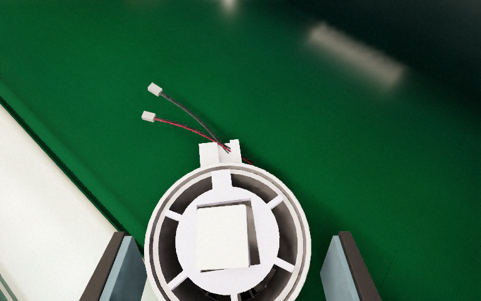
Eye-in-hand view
Q1. How far would my fingertips travel in a straight line to get to the ring at (223, 192)? Report lengths in cm.
A1. I'd put it at 2.8 cm.

Q2. What is the distance that the fingertips are from the point at (478, 241)? Report lengths in cm.
A2. 14.2 cm in a straight line.

Q3. Is the point at (34, 264) positioned to the left or right of the gripper in this frame?
A3. Left, that's it.

Q4. The point at (424, 197): still ahead of the fingertips after they advance 8.7 cm in the direction they face?
A4. No

Q5. Is the point at (424, 197) left or right of the robot hand?
A5. Right, no doubt.

Q6. How far forward must the end effector still travel before its fingertips draw level with the point at (34, 264)? Report lengths in cm.
A6. That'd be 1.2 cm.

